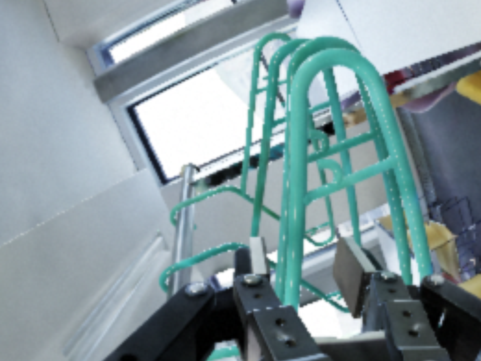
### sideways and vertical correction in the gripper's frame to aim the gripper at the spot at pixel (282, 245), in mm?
left 1 mm, down 17 mm

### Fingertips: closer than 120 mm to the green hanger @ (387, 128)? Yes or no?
yes

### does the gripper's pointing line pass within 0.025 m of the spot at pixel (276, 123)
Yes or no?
no

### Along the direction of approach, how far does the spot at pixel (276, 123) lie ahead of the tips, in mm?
approximately 126 mm

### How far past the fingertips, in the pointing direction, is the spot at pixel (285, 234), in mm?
approximately 46 mm

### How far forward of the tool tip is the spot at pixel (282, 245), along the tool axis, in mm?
approximately 47 mm

